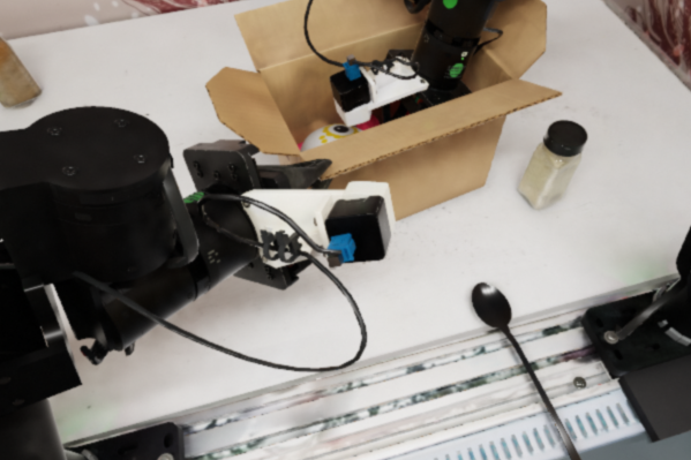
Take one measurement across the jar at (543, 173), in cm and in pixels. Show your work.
True span ≈ 5.7 cm
Edge pixels: (527, 165), (568, 186)
Span in pixels = √((568 − 527)² + (186 − 165)²) = 46 px
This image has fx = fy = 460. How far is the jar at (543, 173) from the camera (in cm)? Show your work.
Distance = focal length × true span / span in pixels = 460 × 5.7 / 46 = 57.0 cm
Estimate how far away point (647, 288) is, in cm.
54.1
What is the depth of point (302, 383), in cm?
49.0
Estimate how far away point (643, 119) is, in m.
0.656
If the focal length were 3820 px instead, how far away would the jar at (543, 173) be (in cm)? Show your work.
Distance = focal length × true span / span in pixels = 3820 × 5.7 / 46 = 473.3 cm
